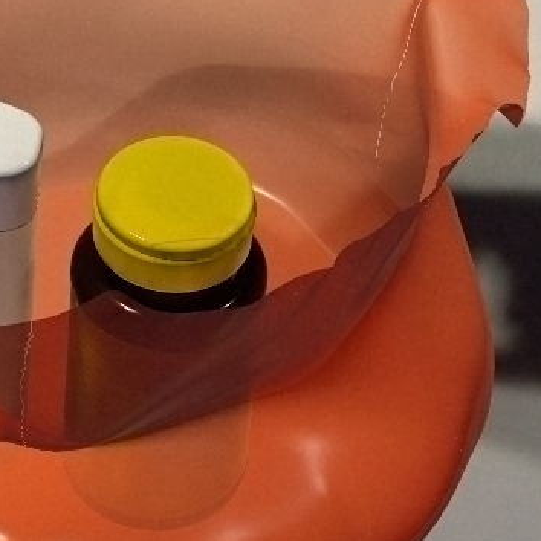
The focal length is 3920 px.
How far back from the lens is the spot at pixel (237, 297)? A rough figure will do.

approx. 98 centimetres

Camera-to-spot at pixel (251, 207) range? A rough figure will do.

approx. 96 centimetres

I'd like to know the distance between the spot at pixel (251, 207) and the spot at pixel (521, 535). A rough figure will do.

approx. 14 centimetres

What's the distance from my viewpoint to the spot at pixel (462, 202)? A rough figure will do.

approx. 112 centimetres

